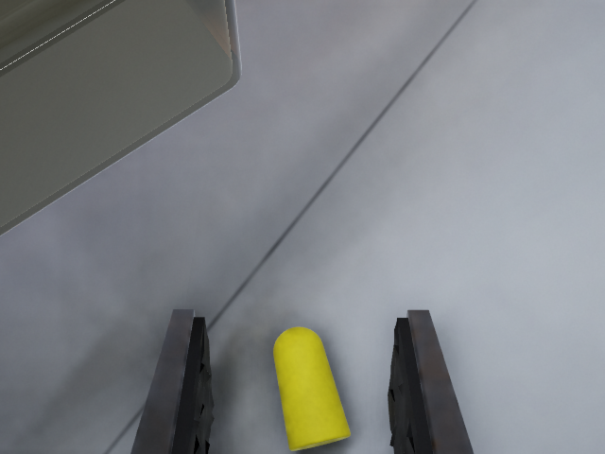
Could you tell me how far apart the yellow foam earplug at pixel [302, 389] and the surface at [494, 41] really are? Use centimetres. Roughly is fine. Reply in plain English.
Answer:
The distance separating the yellow foam earplug at pixel [302, 389] and the surface at [494, 41] is roughly 10 centimeters.
How far back from the lens is the yellow foam earplug at pixel [302, 389]? Use centimetres. Roughly is fine. Reply in plain English.
Answer:
From the viewpoint of this photo, the yellow foam earplug at pixel [302, 389] is 15 centimeters away.
Depth to the surface at [386, 183], please. Use centimetres. Roughly is fine. Reply in plain English.
Answer:
The scene depth at the surface at [386, 183] is 18 centimeters.
how far away is the surface at [207, 252] from the camera in this shot
Use centimetres. Roughly is fine. Reply in plain English.
Answer:
The range from the camera to the surface at [207, 252] is 17 centimeters.
Where along the depth axis is the surface at [494, 41], counting from the camera? Use centimetres. Roughly is fine. Reply in plain English.
Answer:
Relative to the camera, the surface at [494, 41] sits at a depth of 19 centimeters.
